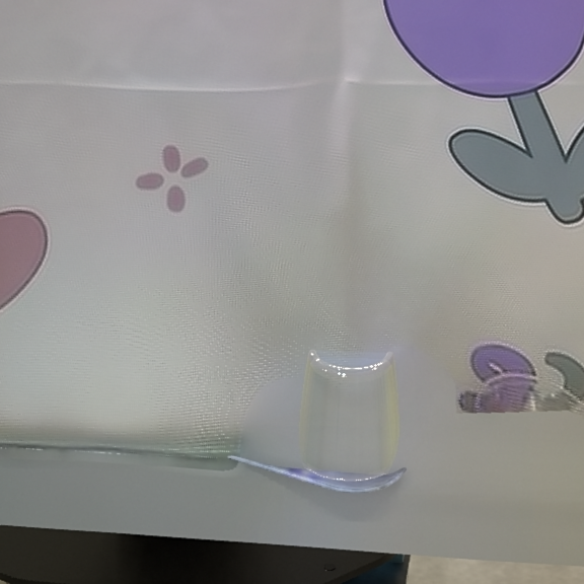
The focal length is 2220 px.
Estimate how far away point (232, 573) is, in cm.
234.1
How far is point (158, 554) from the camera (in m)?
2.37
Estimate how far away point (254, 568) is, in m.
2.35
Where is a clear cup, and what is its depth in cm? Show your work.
Location: (341, 391)
Edges: (347, 480), (351, 351)
Apparent span = sqrt((351 - 347)**2 + (480 - 351)**2) = 129 px
Actual span ~ 9.5 cm
Depth = focal length * actual span / apparent span = 2220 * 9.5 / 129 = 163.5 cm
